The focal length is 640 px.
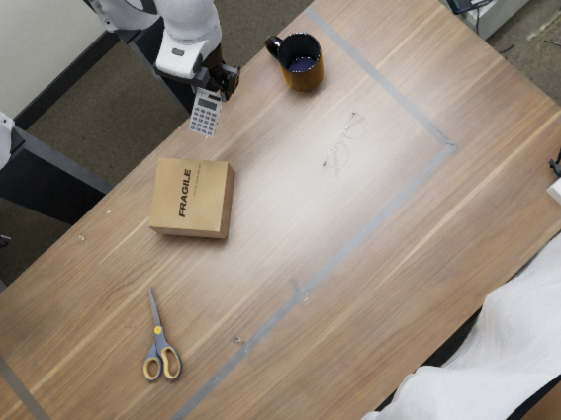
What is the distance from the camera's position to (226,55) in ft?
7.977

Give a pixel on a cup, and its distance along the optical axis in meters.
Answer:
(300, 66), 1.447 meters

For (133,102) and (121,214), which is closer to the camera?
(121,214)

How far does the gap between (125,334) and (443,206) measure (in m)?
0.732

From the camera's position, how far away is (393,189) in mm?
1371

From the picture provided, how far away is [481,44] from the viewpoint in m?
1.409

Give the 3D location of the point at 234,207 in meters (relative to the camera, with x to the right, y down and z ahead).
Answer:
(-0.100, -0.006, 1.409)

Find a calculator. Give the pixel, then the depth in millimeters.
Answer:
(208, 122), 1250 millimeters

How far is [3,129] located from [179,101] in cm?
55.9

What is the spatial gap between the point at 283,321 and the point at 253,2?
1519mm

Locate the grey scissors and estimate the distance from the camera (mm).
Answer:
[160,347], 1353 mm

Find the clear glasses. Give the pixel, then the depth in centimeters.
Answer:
(332, 161), 137.4 centimeters

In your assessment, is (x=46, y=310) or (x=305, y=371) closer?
(x=305, y=371)

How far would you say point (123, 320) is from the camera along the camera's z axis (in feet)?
4.563

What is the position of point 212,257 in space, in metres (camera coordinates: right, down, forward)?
(-0.148, 0.103, 1.393)

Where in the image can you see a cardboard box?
(183, 208)

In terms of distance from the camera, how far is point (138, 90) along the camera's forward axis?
245.1 centimetres

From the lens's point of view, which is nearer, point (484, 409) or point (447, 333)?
point (484, 409)

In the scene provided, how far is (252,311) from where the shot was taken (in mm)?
1358

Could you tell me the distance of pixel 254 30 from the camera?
7.995ft

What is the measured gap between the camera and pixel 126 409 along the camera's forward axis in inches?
53.21

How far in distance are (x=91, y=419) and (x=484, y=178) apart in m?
0.972
